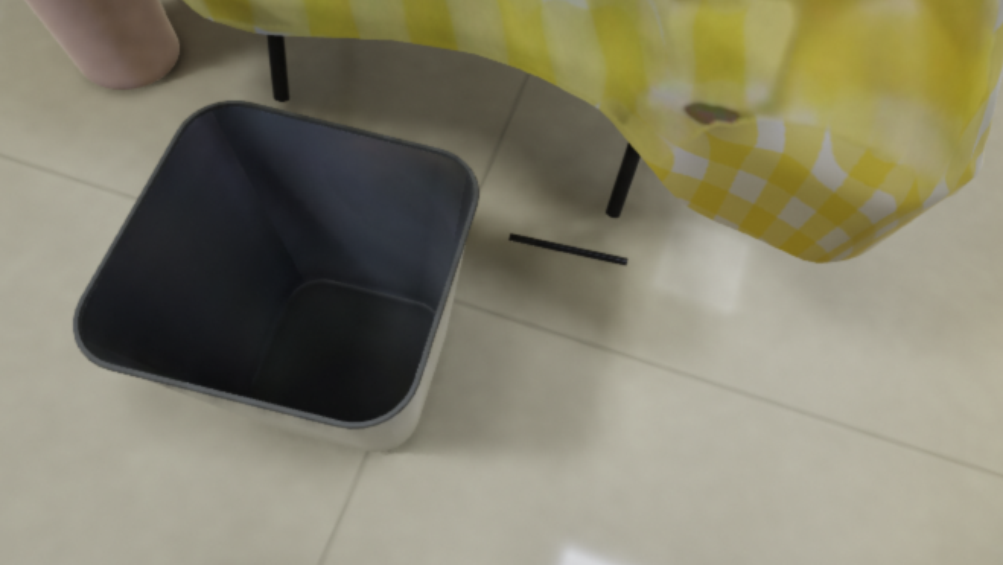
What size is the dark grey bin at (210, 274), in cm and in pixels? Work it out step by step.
True size ~ 24.5 cm
Edge pixels: (120, 229), (450, 311)
Size in pixels = sqrt((450 - 120)**2 + (311 - 229)**2) = 340 px
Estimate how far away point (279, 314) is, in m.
0.726
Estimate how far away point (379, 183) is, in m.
0.592
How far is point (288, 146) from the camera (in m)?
0.577
